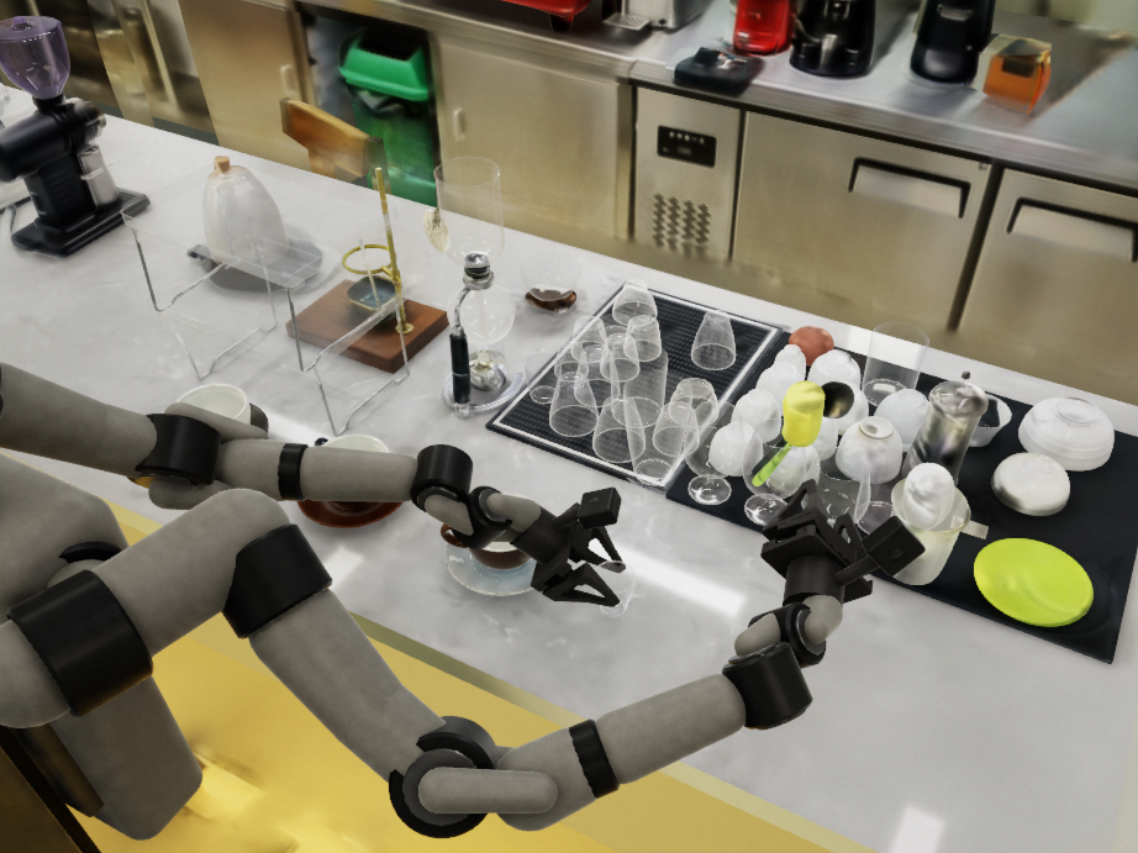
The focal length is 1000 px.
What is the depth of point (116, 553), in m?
0.805
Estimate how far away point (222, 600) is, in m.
0.796
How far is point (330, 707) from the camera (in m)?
0.809
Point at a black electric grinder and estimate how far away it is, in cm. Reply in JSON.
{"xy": [52, 153], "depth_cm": 176.5}
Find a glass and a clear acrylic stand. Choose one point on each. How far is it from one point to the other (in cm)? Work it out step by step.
Glass: at (583, 409), depth ≈ 145.6 cm
Clear acrylic stand: at (242, 228), depth ≈ 138.4 cm
Difference in the image plane ≈ 52.8 cm
Depth difference = 145.6 − 138.4 = 7.2 cm
Straight-line distance = √(difference in the image plane² + depth difference²) = √(52.8² + 7.2²) = 53.3 cm
